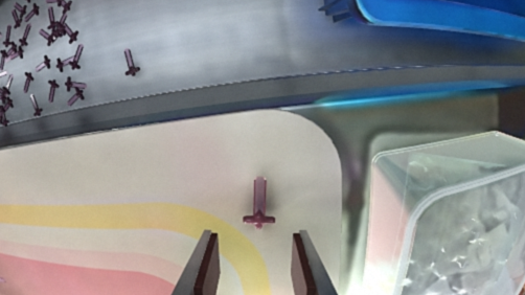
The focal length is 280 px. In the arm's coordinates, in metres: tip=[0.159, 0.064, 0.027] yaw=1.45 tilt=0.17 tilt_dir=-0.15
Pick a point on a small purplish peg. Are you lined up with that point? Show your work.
Small purplish peg: pixel (259, 217)
Where the gripper would land: (255, 223)
Gap right in the picture ~ 0.002 m
Gap up in the picture ~ 0.004 m
Picture right, in the arm's axes = (cos(yaw), sin(yaw)) = (cos(1.45), sin(1.45)) = (0.121, 0.993)
Picture up, in the arm's axes = (-sin(yaw), cos(yaw)) = (-0.993, 0.121)
Move = gap right * picture right + gap up * picture up = 0.002 * (0.121, 0.993) + 0.004 * (-0.993, 0.121) = (-0.004, 0.002) m
Target = tip + move = (0.159, 0.064) + (-0.004, 0.002) = (0.155, 0.066) m
Length of the move = sqrt((-0.004)**2 + 0.002**2) = 0.004 m
Lined up (within 0.02 m)? 0.004 < 0.02, so yes
